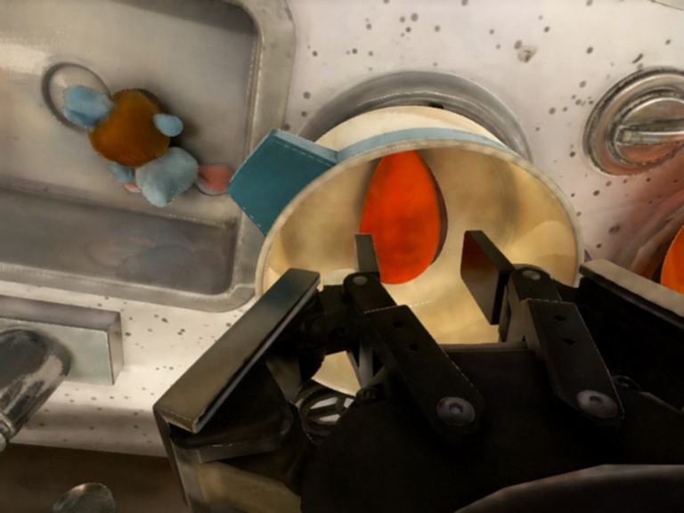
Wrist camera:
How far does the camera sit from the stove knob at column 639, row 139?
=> 189 millimetres
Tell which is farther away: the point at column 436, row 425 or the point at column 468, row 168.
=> The point at column 468, row 168
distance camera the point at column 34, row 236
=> 255 millimetres
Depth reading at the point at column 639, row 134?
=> 188 millimetres
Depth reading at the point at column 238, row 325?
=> 98 millimetres
